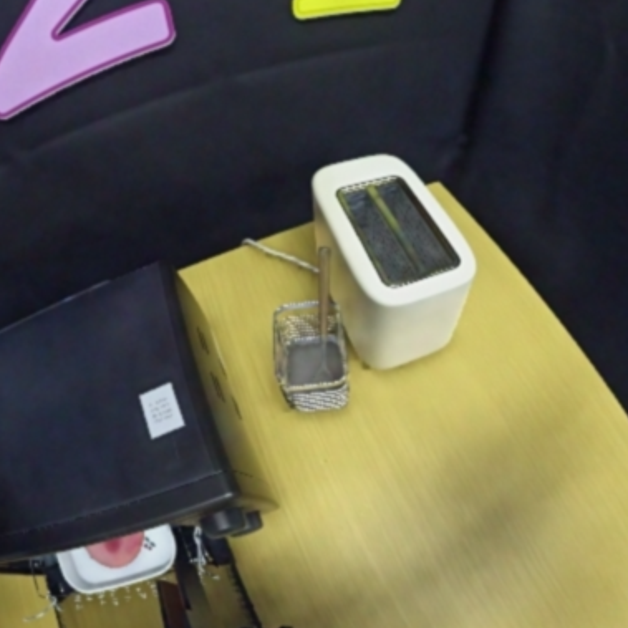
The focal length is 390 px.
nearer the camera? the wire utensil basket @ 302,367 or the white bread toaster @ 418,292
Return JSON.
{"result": "white bread toaster"}
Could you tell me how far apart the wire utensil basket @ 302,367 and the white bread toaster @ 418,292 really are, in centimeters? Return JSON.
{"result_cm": 20.0}
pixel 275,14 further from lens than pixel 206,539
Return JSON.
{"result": true}
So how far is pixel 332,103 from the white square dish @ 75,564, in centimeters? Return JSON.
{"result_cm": 79.4}
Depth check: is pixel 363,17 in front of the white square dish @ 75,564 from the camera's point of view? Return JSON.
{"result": false}
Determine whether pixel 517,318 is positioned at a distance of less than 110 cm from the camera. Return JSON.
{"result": true}
